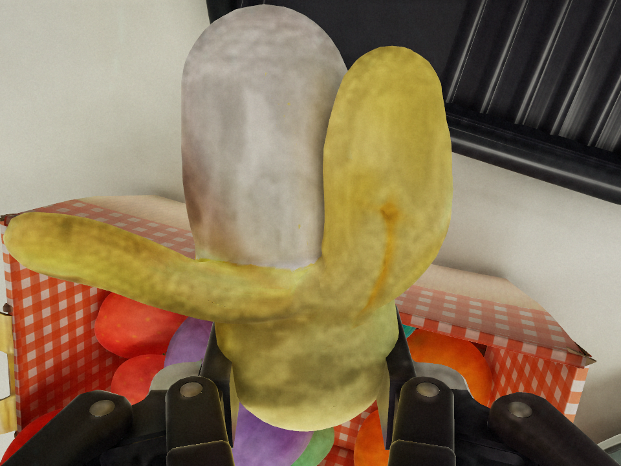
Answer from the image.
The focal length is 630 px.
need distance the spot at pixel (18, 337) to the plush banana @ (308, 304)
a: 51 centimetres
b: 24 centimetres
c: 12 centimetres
b: 24 centimetres
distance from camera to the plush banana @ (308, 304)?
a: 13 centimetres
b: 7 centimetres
a: 13 centimetres
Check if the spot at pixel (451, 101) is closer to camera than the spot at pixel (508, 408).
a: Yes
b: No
b: No
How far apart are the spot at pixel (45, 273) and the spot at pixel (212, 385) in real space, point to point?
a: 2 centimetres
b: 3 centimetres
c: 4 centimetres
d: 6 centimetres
c: 4 centimetres
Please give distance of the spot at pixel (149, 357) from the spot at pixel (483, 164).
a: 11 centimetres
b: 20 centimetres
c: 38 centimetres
b: 20 centimetres
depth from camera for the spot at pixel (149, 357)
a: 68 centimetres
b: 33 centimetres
b: 33 centimetres
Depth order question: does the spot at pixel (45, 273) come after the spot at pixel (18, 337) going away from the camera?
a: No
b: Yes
a: No
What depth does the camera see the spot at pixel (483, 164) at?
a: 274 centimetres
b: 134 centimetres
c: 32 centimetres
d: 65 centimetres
c: 32 centimetres
